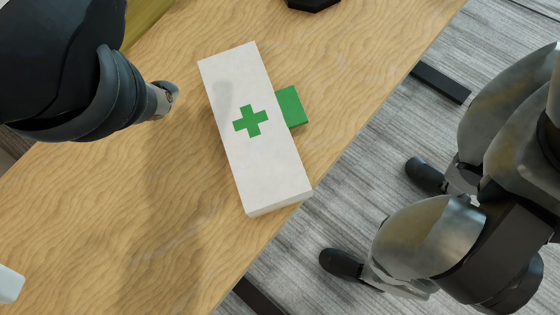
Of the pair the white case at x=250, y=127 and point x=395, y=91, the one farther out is point x=395, y=91.
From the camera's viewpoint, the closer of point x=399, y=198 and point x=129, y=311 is point x=129, y=311.
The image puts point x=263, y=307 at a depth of 99.0 cm.
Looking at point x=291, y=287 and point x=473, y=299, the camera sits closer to point x=473, y=299.
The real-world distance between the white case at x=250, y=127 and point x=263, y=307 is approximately 81.2 cm.
